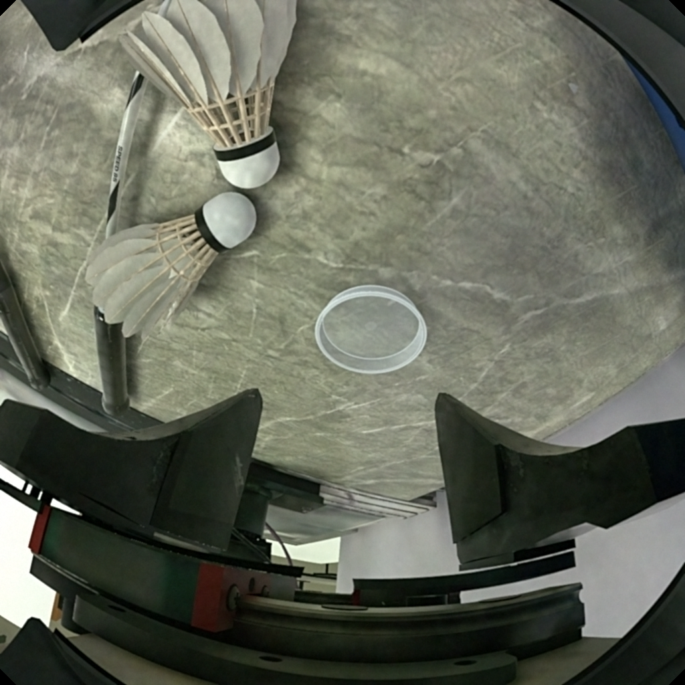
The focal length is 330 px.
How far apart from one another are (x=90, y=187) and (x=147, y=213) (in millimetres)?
46

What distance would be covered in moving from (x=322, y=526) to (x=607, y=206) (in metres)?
0.664

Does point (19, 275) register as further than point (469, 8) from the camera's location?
Yes

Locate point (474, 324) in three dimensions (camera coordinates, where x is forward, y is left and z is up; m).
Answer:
(0.196, -0.084, 0.011)

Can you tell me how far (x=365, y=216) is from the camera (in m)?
0.153

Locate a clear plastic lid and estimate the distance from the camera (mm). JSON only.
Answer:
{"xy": [366, 313], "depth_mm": 196}

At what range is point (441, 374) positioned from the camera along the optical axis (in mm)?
233

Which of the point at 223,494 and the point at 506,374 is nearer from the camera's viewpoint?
the point at 223,494

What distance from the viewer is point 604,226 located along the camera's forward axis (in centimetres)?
13.5

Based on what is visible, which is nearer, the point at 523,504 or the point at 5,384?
the point at 523,504

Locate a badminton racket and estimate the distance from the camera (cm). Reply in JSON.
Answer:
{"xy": [24, 348], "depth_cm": 23.0}

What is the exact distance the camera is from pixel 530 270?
16.4 centimetres

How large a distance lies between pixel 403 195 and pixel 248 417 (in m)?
0.125

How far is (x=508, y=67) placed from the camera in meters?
0.091

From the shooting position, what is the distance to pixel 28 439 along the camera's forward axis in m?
0.035

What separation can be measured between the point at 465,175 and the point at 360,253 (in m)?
0.068

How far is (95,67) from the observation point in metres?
0.089

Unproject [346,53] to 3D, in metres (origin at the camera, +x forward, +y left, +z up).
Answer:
(0.097, -0.002, 0.119)

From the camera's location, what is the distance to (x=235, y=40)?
0.066m
